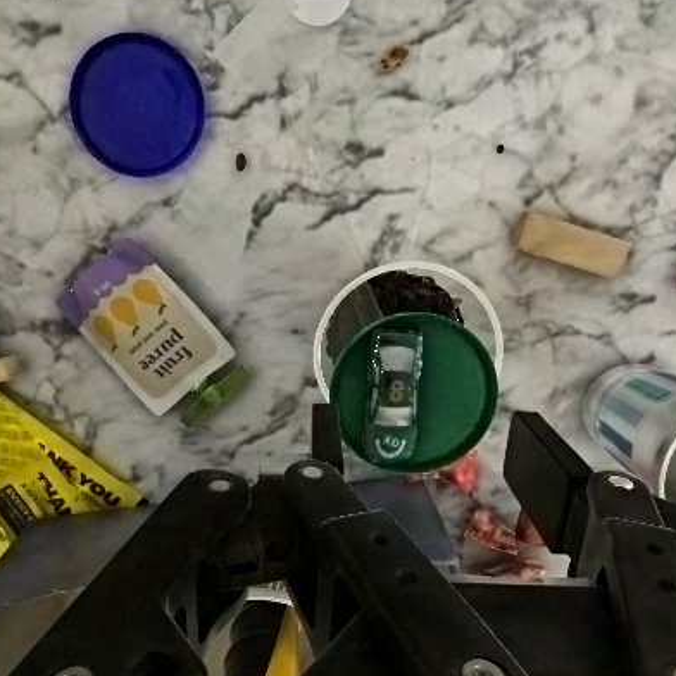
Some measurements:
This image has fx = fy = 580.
How far apart are the fingertips and the blue lid at [128, 123]? Measure in cm.
Answer: 31.7 cm.
How much do the fingers need to go left or right to get in line with the fruit puree pouch at [152, 311]? Measure in cm.
Answer: Left by 13.8 cm.
How far are the pincers' tips from the dark green toy car at [397, 437]? Measure in cm.
Answer: 12.9 cm.
how far left-right is the spot at [209, 14] relative to the hand
Measure in cm.
Answer: Left by 9.5 cm.
Along the line the hand is pointing, how far ahead of the fingertips does the fruit puree pouch at [152, 311] lie? Measure in cm.
Answer: 23.0 cm.
